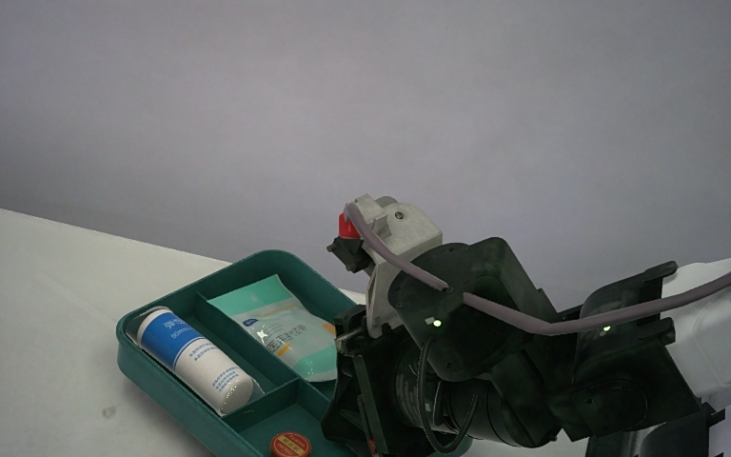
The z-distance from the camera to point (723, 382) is 1.3m.
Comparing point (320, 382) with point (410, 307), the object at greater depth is point (320, 382).
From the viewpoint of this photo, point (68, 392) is 1.5m away.
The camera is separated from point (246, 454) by 1.4m.
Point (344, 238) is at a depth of 1.4m.
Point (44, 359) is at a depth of 1.6m.
